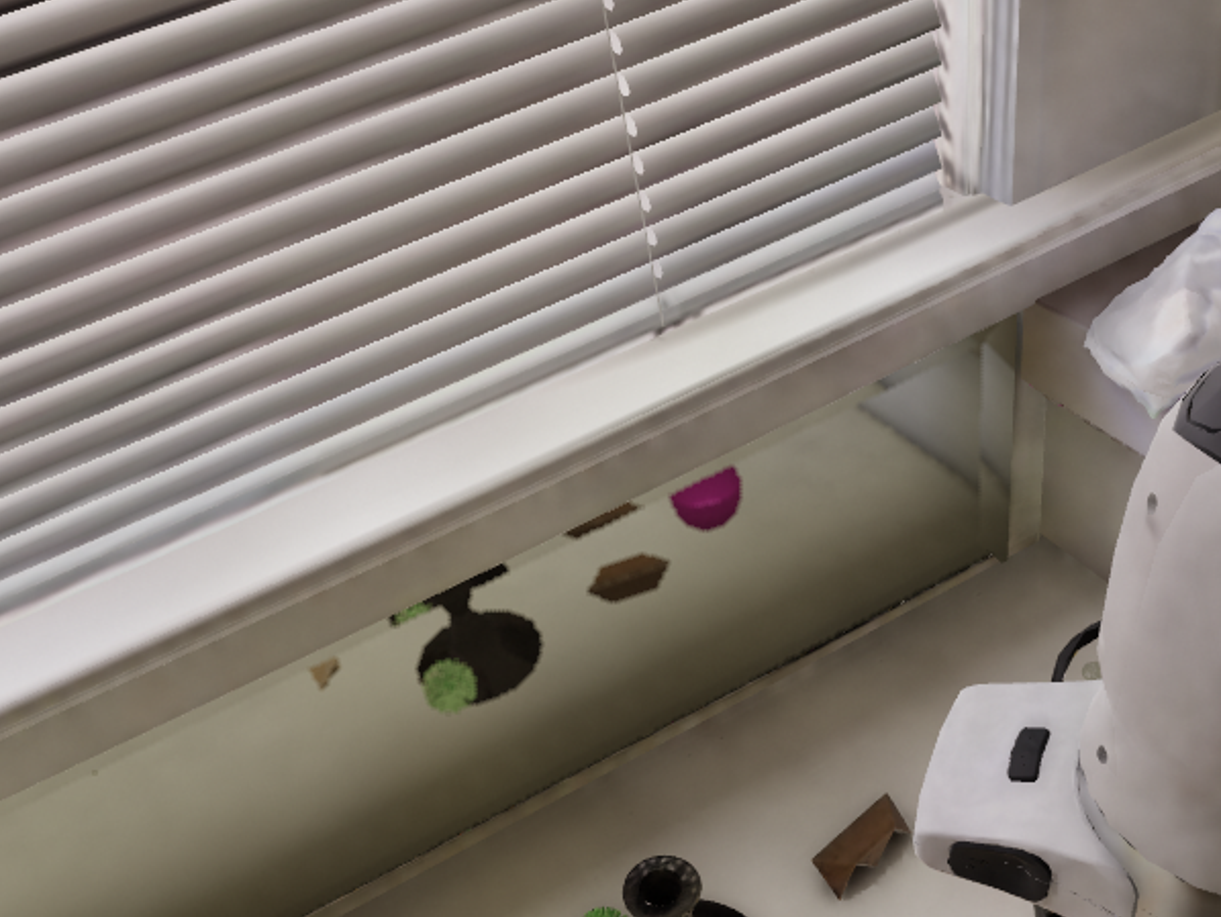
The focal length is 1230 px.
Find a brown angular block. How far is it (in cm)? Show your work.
Location: (840, 864)
Edges: (825, 879), (898, 811)
Size in pixels = sqrt((898 - 825)^2 + (879 - 811)^2) = 100 px
Physical size: about 6.1 cm
Distance = focal length * physical size / size in pixels = 1230 * 6.1 / 100 = 75.0 cm
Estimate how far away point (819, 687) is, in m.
0.830
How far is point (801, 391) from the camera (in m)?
0.691
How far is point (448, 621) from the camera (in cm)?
67.4
